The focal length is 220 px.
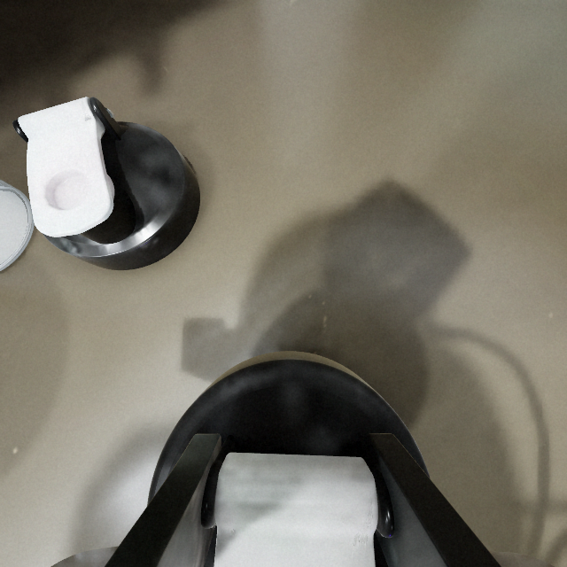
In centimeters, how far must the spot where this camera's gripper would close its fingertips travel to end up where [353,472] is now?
2.0

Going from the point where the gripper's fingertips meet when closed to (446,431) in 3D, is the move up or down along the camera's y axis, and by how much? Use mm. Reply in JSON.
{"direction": "down", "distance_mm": 32}

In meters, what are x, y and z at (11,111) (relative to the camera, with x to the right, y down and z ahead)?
(-0.209, -0.133, 0.168)

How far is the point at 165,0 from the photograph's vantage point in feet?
0.621

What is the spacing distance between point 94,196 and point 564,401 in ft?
0.887

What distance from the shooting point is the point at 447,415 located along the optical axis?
0.409 feet

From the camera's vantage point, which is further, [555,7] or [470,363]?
[555,7]

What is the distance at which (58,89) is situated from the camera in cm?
17.2

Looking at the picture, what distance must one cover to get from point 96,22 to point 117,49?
0.037 meters

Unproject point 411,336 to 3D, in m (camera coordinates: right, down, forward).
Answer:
(0.078, 0.032, 0.133)

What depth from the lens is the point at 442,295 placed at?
0.452ft

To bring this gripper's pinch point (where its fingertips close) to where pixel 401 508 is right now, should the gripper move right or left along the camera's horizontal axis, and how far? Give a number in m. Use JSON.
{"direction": "right", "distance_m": 0.020}

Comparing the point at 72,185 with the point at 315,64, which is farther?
the point at 315,64

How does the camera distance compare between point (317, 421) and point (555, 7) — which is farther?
point (555, 7)

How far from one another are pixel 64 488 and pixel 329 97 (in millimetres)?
303

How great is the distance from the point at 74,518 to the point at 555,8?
1.633 feet

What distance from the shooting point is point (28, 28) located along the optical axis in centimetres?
18.4

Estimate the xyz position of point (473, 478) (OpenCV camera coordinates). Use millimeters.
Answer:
(103, 106, 119)

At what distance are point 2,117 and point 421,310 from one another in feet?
1.101

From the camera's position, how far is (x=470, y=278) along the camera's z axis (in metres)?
0.140

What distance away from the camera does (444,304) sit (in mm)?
137

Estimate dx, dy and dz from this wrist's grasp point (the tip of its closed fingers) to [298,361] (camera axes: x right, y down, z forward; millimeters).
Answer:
(3, -23, 18)

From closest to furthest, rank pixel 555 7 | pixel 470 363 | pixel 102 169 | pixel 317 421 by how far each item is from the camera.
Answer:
pixel 317 421 → pixel 102 169 → pixel 470 363 → pixel 555 7

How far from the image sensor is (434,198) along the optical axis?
0.495 ft

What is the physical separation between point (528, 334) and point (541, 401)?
38mm

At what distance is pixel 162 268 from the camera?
0.143 m

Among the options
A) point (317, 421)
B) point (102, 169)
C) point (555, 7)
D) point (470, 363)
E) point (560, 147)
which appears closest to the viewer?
point (317, 421)
